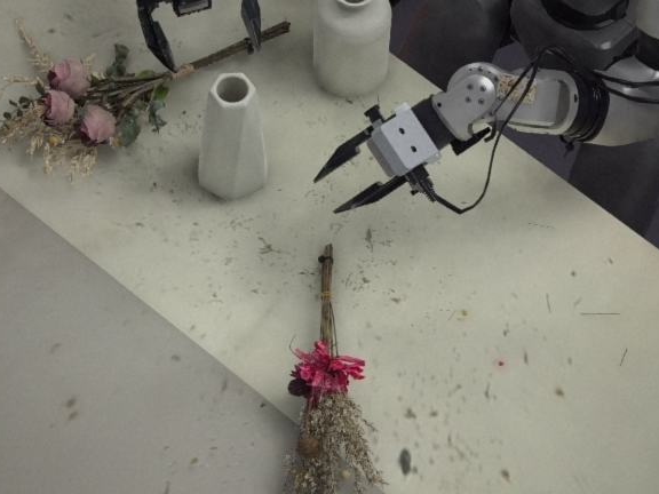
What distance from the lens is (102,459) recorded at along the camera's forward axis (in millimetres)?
2693

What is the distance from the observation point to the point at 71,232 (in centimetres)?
282.2

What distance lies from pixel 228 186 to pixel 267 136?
8.9 cm

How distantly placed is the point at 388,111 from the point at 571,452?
0.42 m

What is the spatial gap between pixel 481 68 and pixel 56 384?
1.654 feet

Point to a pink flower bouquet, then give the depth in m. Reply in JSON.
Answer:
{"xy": [61, 98], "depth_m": 2.822}

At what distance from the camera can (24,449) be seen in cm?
269.6

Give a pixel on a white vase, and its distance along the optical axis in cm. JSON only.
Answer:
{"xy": [363, 56], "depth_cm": 285.4}

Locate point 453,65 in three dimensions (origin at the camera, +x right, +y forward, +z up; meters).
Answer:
(0.135, 3.116, 0.197)

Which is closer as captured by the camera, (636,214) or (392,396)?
(392,396)

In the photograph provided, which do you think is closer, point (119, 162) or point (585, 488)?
point (585, 488)

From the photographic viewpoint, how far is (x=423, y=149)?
2.66 meters

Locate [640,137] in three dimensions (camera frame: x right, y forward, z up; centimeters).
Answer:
(29.8, 275.6, 10.5)

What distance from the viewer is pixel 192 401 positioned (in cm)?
272.8

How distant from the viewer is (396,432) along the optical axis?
106.85 inches

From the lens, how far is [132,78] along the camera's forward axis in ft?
9.43

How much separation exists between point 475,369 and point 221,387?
0.802 feet

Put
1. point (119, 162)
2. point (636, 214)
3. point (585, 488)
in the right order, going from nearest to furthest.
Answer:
point (585, 488)
point (119, 162)
point (636, 214)

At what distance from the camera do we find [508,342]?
2769mm
